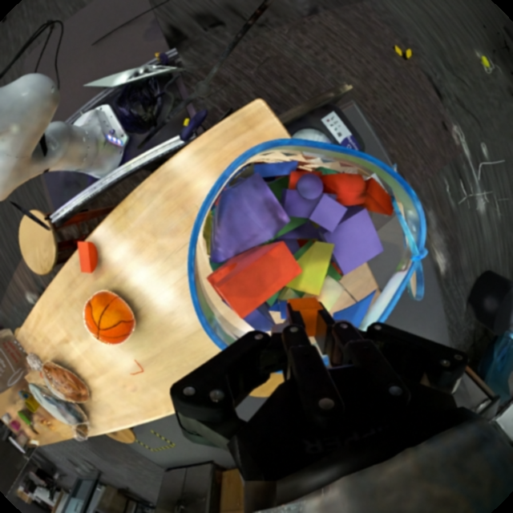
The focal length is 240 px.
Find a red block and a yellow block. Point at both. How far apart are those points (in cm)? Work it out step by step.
Red block: at (236, 279), depth ~ 21.1 cm
Yellow block: at (314, 273), depth ~ 30.3 cm
Offset across the image ~ 9.2 cm
Depth offset = 30.3 - 21.1 = 9.2 cm
Distance = sqrt(offset across the image**2 + depth offset**2) = sqrt(9.2**2 + 9.2**2) = 13.0 cm
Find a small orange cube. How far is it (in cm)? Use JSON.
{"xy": [305, 304], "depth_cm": 15.3}
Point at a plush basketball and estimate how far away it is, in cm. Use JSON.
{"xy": [108, 314], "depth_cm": 46.4}
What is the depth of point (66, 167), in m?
0.383
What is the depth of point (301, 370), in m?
0.078
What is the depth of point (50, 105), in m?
0.222
